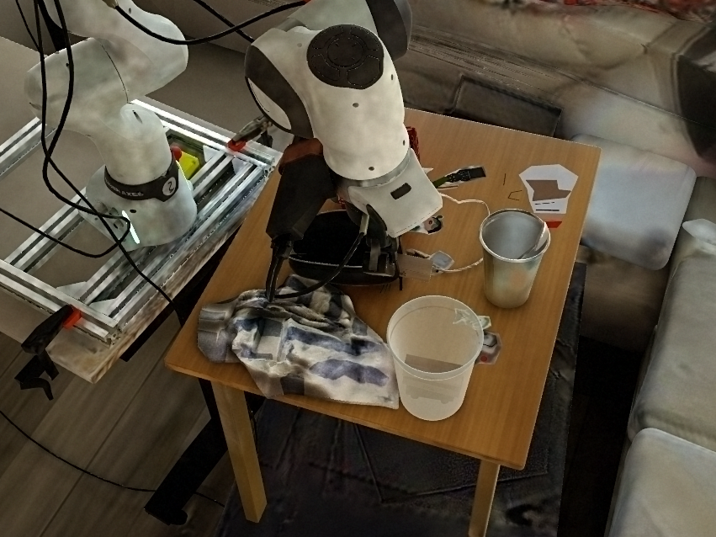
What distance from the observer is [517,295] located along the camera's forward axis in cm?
118.3

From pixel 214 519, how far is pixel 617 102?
4.624 ft

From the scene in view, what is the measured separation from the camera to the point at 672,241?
1928mm

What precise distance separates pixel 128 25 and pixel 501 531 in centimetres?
106.3

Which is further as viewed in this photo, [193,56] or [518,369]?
[193,56]

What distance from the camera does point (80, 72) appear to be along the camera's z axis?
1260 mm

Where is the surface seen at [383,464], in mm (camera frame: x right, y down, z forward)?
(49, 377, 1650)

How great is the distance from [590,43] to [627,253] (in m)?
0.562

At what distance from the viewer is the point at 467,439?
1083 millimetres

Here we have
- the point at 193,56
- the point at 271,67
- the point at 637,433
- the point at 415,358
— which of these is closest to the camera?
the point at 271,67

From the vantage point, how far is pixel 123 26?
122.3 centimetres

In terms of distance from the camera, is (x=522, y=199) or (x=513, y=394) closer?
(x=513, y=394)

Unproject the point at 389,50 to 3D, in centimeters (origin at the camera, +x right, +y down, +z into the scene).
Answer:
(3.1, -21.8, 85.9)

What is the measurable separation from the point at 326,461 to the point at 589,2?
4.327 feet

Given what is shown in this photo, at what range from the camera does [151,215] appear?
1501 millimetres

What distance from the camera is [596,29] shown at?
210.3cm

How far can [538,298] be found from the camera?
4.000ft
